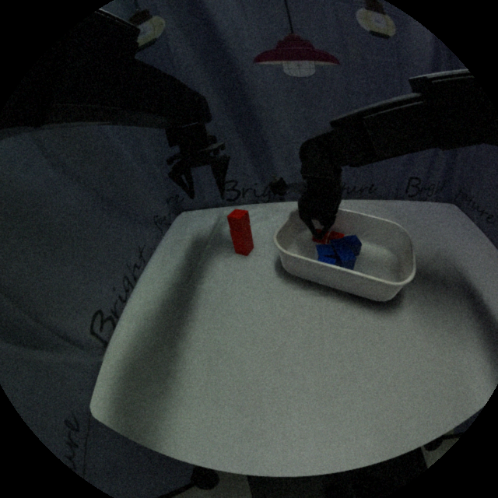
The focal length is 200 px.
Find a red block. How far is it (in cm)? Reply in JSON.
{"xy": [239, 215], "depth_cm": 36.9}
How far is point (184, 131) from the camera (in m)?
0.273
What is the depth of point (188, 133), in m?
0.276
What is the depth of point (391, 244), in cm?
34.4
